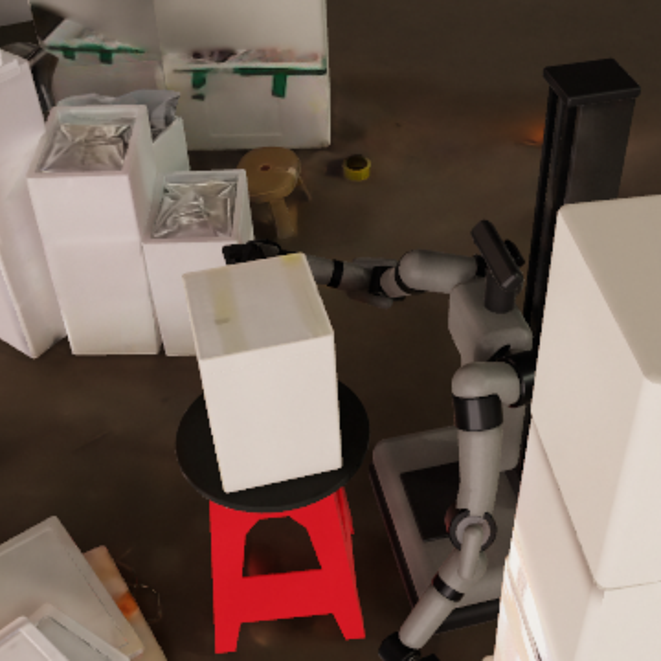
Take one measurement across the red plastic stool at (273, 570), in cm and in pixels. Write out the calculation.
True span ≈ 29.5 cm
Endpoints: (213, 577), (354, 562)
Apparent span = sqrt((354 - 213)^2 + (577 - 562)^2) = 142 px
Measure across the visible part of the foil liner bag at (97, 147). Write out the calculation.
True span ≈ 21.3 cm
Endpoints: (46, 147), (128, 147)
Apparent span = 128 - 46 = 82 px
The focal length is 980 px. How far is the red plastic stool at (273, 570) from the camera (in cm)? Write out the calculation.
Distance = focal length * true span / apparent span = 980 * 29.5 / 142 = 203.6 cm
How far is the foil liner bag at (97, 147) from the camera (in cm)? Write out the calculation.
Distance = focal length * true span / apparent span = 980 * 21.3 / 82 = 254.6 cm
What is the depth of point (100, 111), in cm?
271.8
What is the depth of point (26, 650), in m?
2.055
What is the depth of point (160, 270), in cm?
267.8
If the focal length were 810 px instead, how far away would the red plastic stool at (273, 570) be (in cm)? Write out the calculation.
Distance = focal length * true span / apparent span = 810 * 29.5 / 142 = 168.3 cm
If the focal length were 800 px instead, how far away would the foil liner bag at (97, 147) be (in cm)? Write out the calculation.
Distance = focal length * true span / apparent span = 800 * 21.3 / 82 = 207.8 cm
